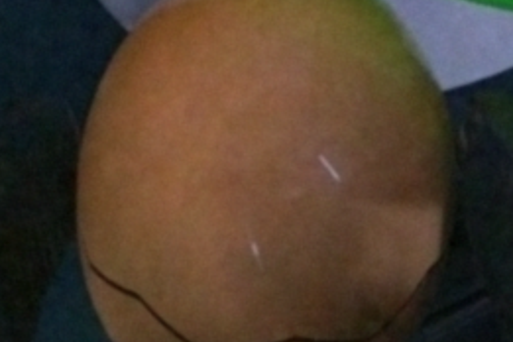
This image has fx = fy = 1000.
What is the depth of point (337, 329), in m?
0.10
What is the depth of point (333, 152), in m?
0.09
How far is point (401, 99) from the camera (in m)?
0.09
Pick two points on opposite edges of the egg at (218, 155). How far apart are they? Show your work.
Real size ~ 3.7 cm
Edges: (77, 170), (451, 133)
Size in pixels = sqrt((451 - 77)**2 + (170 - 133)**2) = 376 px
